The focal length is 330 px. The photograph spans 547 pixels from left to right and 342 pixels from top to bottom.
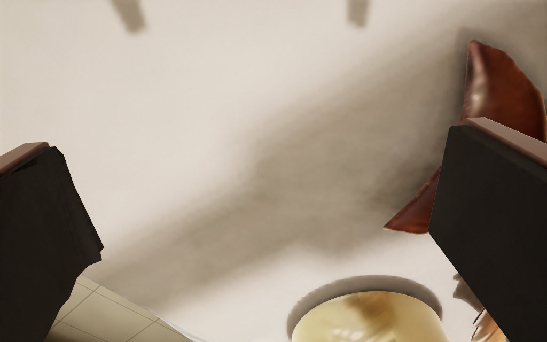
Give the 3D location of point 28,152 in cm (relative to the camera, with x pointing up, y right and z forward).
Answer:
(0.3, -4.3, 5.7)

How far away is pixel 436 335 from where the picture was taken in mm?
194

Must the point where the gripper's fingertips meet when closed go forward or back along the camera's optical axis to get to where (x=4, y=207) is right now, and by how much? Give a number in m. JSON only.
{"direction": "back", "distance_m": 0.020}

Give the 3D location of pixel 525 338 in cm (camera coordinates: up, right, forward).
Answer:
(-2.4, 3.5, 4.6)

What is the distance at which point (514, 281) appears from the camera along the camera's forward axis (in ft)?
0.155

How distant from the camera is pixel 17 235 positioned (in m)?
0.050

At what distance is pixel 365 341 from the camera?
184 mm

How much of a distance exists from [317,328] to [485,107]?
0.518 feet

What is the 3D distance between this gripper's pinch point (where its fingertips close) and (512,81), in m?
0.111

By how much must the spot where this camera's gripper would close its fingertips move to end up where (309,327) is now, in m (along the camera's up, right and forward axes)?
(-0.097, 0.026, 0.145)

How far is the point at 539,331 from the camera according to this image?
0.043 meters

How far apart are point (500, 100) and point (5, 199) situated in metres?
0.149

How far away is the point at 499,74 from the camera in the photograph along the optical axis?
12.0cm

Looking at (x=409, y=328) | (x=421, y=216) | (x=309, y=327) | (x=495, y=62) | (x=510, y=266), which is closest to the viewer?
(x=510, y=266)

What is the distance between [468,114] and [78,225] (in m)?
0.134

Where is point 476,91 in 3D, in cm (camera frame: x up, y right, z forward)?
(3.0, 7.7, 12.3)

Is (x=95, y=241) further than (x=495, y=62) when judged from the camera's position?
No

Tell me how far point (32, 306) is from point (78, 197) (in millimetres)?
21

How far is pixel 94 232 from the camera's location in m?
0.069

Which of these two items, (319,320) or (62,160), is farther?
(319,320)

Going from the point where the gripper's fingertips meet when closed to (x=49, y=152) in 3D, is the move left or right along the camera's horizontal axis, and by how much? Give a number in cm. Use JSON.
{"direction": "left", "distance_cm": 3.8}

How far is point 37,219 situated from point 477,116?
14.1 centimetres

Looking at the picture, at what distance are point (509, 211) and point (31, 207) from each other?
0.243 feet

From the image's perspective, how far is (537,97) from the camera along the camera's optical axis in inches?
4.76

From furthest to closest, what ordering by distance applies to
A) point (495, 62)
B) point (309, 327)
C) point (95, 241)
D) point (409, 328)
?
point (309, 327), point (409, 328), point (495, 62), point (95, 241)

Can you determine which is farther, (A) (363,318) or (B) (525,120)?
(A) (363,318)

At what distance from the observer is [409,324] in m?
0.192
